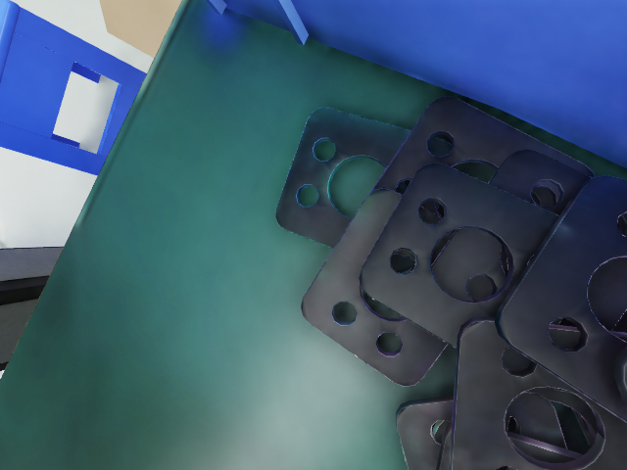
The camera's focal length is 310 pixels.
Query: Report the depth value at the spot at pixel 122,94. Use inches. Format: JSON
Result: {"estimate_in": 33.5}
Query: Report the depth value at the spot at pixel 359,212. Use inches. Format: JSON
Result: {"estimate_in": 4.4}
Query: Report the depth value at the dark grey face plate seen at 364,136. Use inches. Format: JSON
Result: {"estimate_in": 4.6}
Query: Report the depth value at the spot at pixel 420,263. Use inches. Format: JSON
Result: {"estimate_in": 4.0}
